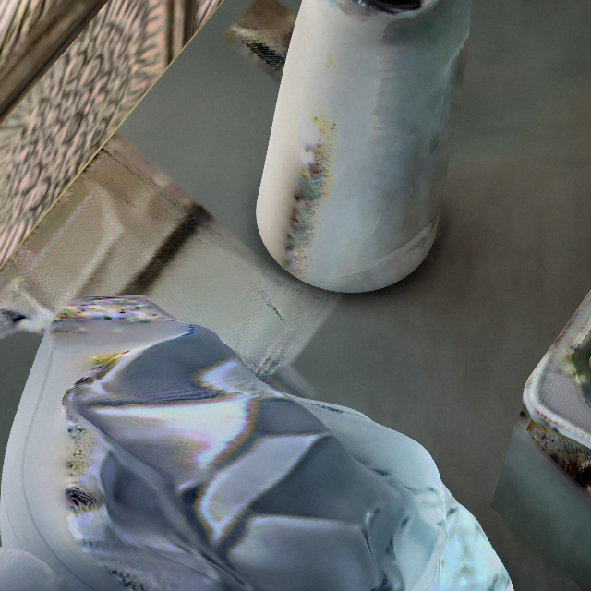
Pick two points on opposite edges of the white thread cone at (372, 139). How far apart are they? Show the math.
Real span ≈ 7.0 cm
Edges: (273, 121), (449, 154)
Span in the image = √((449 − 273)² + (154 − 121)²) = 179 px
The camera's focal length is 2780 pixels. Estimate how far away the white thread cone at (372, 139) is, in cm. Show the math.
Distance from the camera = focal length × real span ÷ span in the image = 2780 × 7.0 ÷ 179 = 108.7 cm
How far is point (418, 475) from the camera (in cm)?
97.4
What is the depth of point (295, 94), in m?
1.058
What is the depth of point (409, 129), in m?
1.046
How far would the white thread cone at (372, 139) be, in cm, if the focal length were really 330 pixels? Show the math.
Distance from the camera = focal length × real span ÷ span in the image = 330 × 7.0 ÷ 179 = 12.9 cm
